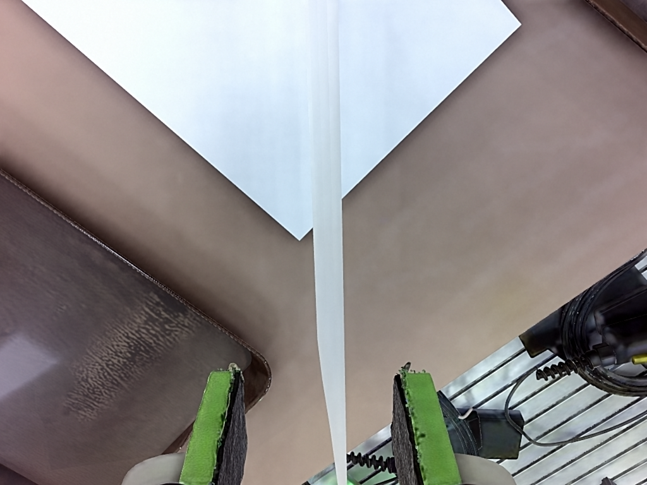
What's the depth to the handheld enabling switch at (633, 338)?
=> ~58.2 centimeters
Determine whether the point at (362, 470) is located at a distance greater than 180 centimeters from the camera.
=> no
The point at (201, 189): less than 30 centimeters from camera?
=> no
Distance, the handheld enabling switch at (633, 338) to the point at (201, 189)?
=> ~45.8 centimeters
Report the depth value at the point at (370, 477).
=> ~73.7 centimeters
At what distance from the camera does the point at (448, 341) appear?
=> ~47.5 centimeters
